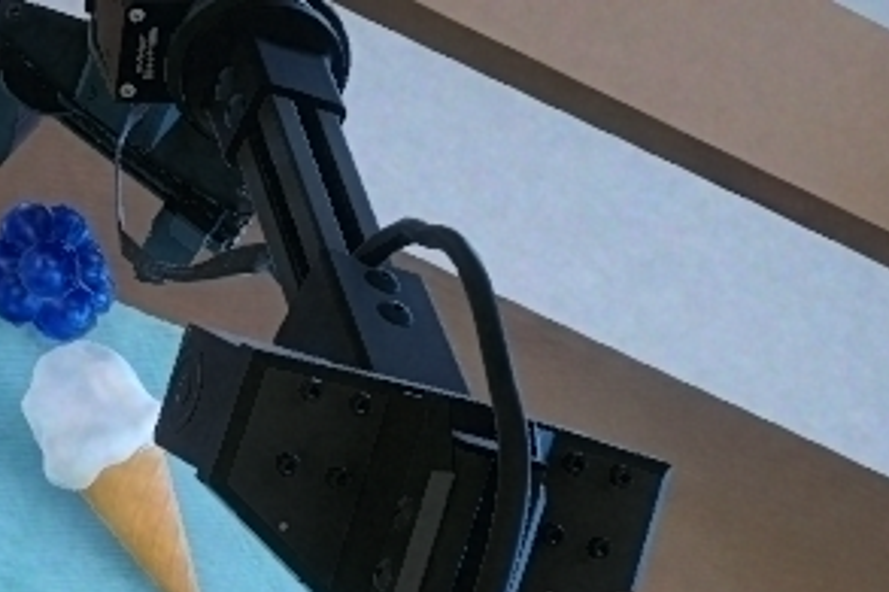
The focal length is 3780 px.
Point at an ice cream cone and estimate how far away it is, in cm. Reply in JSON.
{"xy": [119, 472], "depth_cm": 115.1}
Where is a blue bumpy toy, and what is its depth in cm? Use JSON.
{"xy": [19, 265], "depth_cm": 120.5}
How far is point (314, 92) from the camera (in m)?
0.958
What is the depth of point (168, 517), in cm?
115.6
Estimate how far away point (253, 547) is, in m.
1.200
